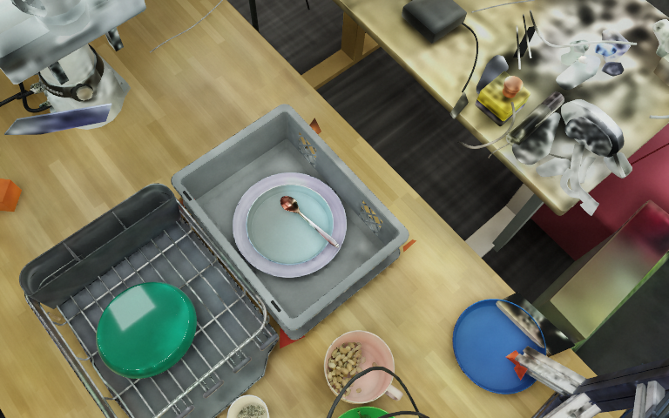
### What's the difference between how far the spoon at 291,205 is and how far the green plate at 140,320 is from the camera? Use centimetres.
Approximately 18.8 centimetres.

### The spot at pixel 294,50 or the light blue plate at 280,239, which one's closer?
The light blue plate at 280,239.

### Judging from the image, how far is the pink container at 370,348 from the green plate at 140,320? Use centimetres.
Approximately 43.5 centimetres.

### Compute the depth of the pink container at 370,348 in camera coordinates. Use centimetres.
Approximately 107.3 centimetres.

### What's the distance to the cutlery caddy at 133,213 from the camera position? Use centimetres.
Approximately 107.4 centimetres.

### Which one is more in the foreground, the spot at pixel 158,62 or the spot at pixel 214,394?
The spot at pixel 214,394.

